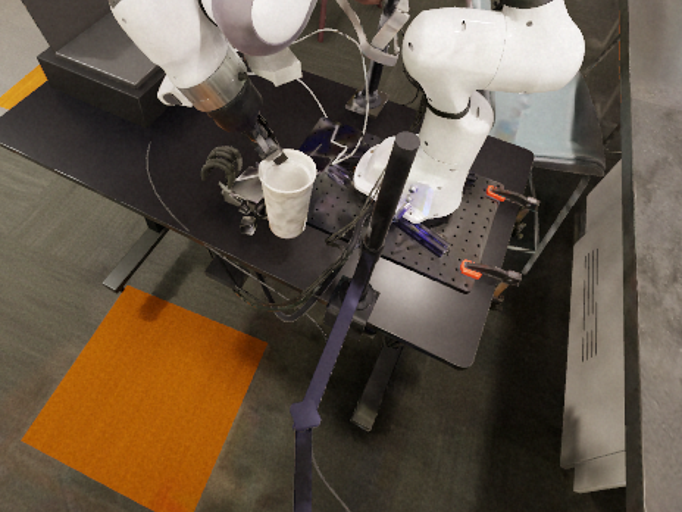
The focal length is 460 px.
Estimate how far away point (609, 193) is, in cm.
183.0
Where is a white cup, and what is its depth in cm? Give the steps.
Pixel: (285, 181)
Edge pixels: (287, 148), (287, 237)
Size in the image = 237 - 148 = 89 px
True size ≈ 15.8 cm
Distance = focal length * true size / size in the image = 460 * 15.8 / 89 = 81.7 cm
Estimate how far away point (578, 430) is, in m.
1.463
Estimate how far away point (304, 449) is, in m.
0.532
